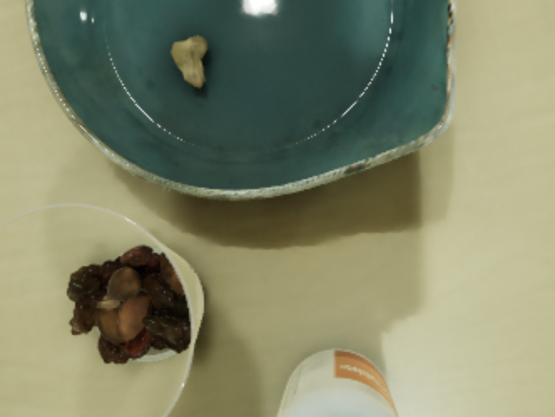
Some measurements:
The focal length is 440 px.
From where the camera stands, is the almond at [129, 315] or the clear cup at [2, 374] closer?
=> the clear cup
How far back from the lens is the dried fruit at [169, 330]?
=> about 199 mm
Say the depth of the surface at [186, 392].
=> about 218 mm
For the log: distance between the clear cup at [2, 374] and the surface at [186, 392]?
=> about 78 mm
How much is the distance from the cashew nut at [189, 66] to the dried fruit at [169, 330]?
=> about 118 mm
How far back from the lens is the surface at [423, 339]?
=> about 204 mm
